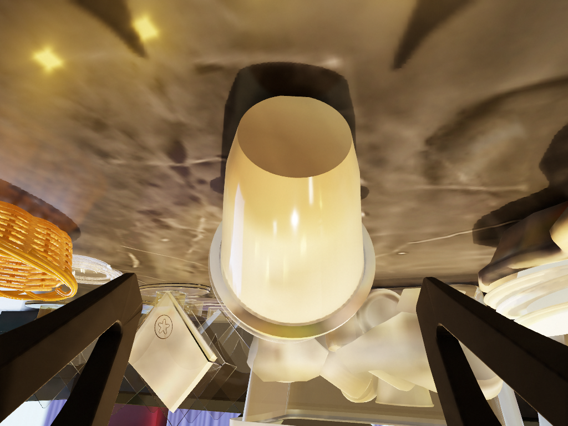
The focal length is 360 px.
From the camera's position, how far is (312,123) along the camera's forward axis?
0.470ft

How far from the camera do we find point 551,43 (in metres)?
0.125

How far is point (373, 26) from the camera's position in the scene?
0.400 ft

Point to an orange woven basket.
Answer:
(45, 247)

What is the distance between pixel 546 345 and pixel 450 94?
0.111 metres

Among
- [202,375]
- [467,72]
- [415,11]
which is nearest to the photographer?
[415,11]

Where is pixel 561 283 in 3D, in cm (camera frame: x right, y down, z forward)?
(16.4, 4.1, 21.1)

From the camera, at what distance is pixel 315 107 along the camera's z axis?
0.149 meters

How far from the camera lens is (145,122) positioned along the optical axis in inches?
6.84

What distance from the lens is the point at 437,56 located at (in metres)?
0.132

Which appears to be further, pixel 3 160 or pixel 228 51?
pixel 3 160

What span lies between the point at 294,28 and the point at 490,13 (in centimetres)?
6.4

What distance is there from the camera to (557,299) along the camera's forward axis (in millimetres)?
217

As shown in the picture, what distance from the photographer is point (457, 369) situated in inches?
3.79

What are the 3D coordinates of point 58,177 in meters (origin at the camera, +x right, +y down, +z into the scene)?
(-0.143, -0.023, 0.227)

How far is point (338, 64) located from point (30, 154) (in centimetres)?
18.0

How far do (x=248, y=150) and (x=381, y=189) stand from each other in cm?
11.9

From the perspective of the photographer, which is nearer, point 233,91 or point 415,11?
point 415,11
